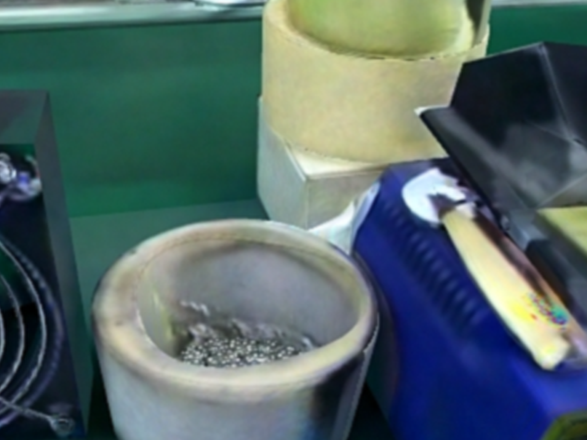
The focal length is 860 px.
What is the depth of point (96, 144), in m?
0.52
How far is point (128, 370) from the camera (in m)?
0.29
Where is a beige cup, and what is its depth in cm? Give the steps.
Pixel: (231, 426)
Opposite edges: (97, 358), (370, 358)
Size in the image = 370 − 97 = 273 px
Physical size ≈ 9.6 cm
Distance from the camera = focal length × physical size ÷ size in the image = 860 × 9.6 ÷ 273 = 30.2 cm
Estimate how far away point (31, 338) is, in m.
0.32
